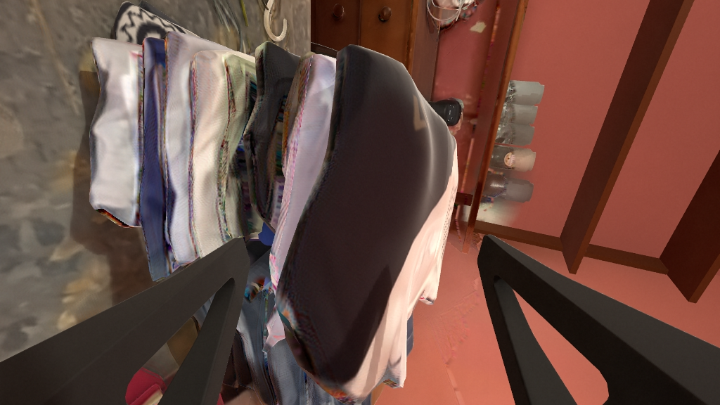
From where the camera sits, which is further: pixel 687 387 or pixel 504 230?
pixel 504 230

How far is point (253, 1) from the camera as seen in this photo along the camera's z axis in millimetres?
398

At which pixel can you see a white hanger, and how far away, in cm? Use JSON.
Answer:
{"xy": [272, 36], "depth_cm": 43.7}

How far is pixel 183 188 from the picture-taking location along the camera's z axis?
8.73 inches

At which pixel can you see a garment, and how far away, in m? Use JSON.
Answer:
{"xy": [295, 83], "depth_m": 0.175}

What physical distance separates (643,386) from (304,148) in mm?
154

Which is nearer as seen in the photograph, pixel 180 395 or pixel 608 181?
pixel 180 395

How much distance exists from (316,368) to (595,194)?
1304 mm

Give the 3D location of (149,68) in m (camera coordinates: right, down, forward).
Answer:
(-0.150, -0.095, 0.222)

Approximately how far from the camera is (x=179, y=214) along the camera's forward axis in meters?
0.220

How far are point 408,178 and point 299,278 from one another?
2.74 inches

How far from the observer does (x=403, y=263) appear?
167mm

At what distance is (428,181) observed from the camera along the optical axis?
0.177 m

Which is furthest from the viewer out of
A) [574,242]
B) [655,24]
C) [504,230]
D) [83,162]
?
[504,230]

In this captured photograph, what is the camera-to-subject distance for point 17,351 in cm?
24.5

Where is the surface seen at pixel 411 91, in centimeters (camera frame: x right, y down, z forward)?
(2.5, -5.4, 15.3)

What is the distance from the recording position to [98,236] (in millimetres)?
283

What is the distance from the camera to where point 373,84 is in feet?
0.414

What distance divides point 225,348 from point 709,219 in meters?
1.559
